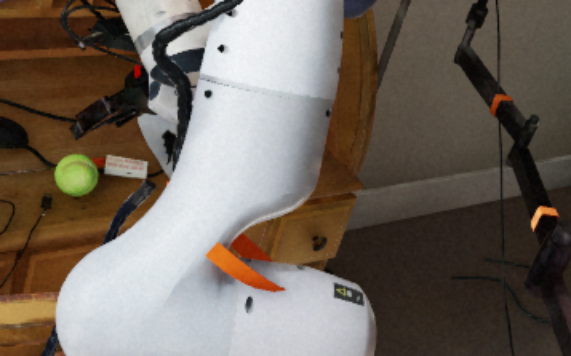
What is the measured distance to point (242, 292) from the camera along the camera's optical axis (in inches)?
28.83

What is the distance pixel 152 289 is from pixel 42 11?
0.971 metres

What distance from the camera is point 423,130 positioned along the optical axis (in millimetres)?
2713

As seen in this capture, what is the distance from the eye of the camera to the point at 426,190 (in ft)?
9.475

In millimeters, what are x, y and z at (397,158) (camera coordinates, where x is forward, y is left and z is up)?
(2734, -329, 56)

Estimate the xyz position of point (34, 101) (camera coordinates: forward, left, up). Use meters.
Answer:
(1.622, 0.427, 0.132)

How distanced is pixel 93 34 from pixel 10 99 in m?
0.424

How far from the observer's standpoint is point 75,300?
0.716 m

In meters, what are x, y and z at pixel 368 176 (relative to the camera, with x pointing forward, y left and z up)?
(2.714, -0.242, 0.005)

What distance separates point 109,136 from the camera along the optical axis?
1.596 metres

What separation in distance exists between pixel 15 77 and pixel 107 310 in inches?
41.43

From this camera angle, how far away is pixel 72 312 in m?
0.716

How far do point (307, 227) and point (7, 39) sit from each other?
25.39 inches

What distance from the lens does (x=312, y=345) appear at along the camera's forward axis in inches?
28.91

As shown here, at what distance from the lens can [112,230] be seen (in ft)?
2.629

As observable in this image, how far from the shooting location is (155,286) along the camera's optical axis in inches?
27.91
